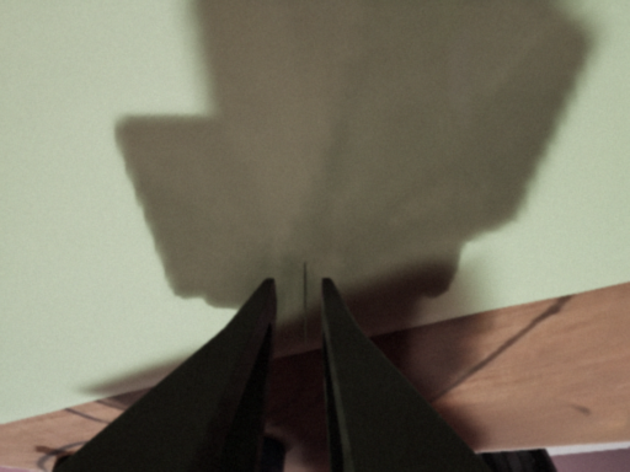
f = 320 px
1. In this picture, how far from the camera is the surface at (147, 159), in cm? Answer in JSON.
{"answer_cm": 9.1}
2. What's the distance from my viewpoint to the surface at (49, 258), in cm? Answer in JSON.
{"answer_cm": 11.3}
3. Which is more close to camera, the surface at (341, 175) or the surface at (436, 305)? Answer in JSON.
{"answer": "surface at (341, 175)"}
4. Distance of the surface at (565, 197) from the lens, in cm? Answer in JSON.
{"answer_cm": 9.9}
5. Now find how far the surface at (565, 197) is from the surface at (147, 159). Report lengths in cm. Answer in JSON.
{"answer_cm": 12.7}
